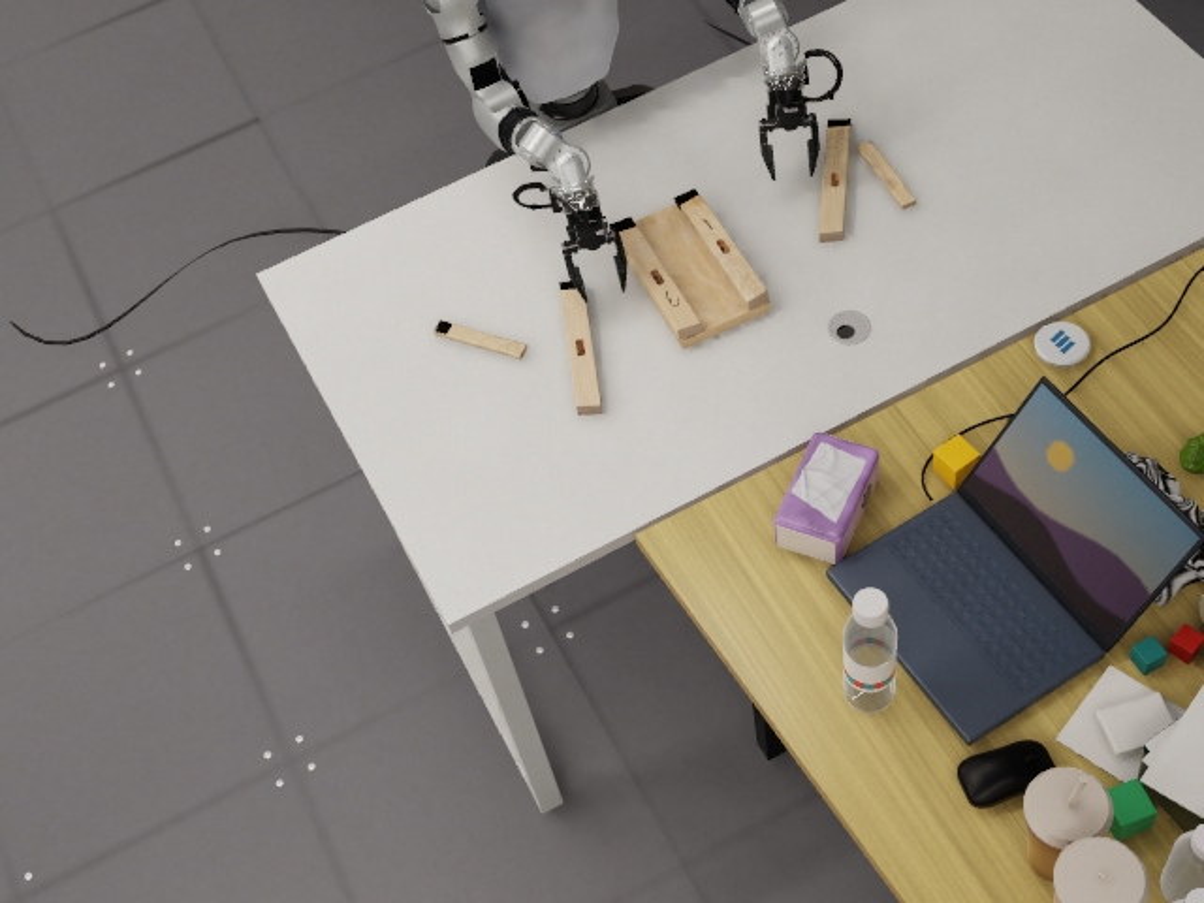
### I'm curious how wide the tissue at [819, 490] is.
0.07 meters

### distance from camera to the tissue at [819, 490]?
2.10 meters

